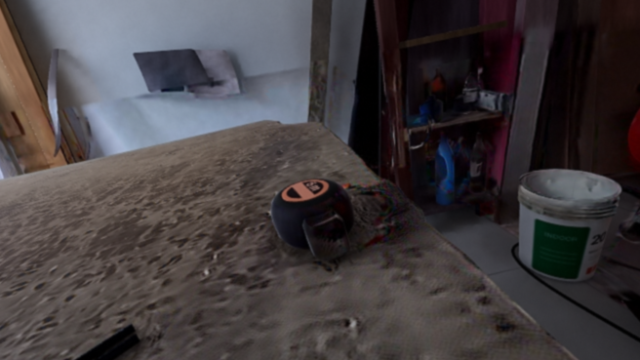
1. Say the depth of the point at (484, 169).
Approx. 1.50 m.
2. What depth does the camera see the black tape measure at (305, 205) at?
Approx. 0.21 m.
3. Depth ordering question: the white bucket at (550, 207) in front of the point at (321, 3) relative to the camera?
Yes.
